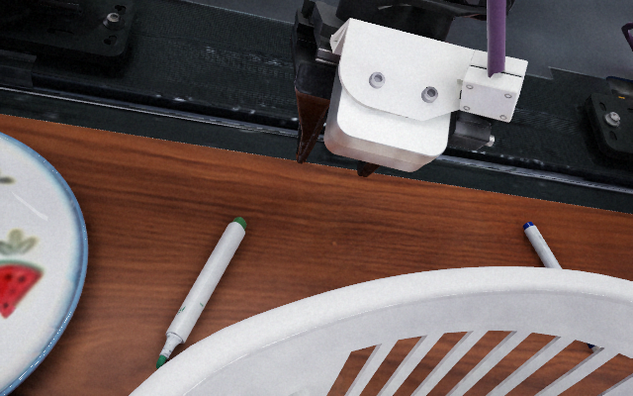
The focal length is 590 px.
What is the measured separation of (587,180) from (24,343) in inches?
18.46

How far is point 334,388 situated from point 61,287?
173mm

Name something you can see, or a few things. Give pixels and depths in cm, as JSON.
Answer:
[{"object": "white pen", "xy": [547, 261], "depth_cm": 45.0}, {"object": "white basket", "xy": [268, 346], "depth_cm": 19.7}]

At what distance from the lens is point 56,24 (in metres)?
0.441

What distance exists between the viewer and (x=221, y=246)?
0.384 meters

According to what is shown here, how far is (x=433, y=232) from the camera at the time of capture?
44.9cm

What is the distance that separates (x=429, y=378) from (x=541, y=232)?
0.747 ft

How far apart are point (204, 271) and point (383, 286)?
183mm

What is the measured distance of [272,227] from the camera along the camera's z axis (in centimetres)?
41.7

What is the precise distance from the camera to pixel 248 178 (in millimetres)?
435

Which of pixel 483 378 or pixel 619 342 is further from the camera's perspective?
pixel 483 378

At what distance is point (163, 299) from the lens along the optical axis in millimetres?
368

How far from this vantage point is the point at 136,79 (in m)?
0.457

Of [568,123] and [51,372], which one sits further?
[568,123]

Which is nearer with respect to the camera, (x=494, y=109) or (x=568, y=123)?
(x=494, y=109)

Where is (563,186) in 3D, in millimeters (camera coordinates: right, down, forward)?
(223, -10, 533)

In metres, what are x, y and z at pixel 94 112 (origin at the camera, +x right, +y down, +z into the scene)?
(-0.170, -0.066, 0.453)

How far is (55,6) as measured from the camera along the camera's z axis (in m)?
0.420
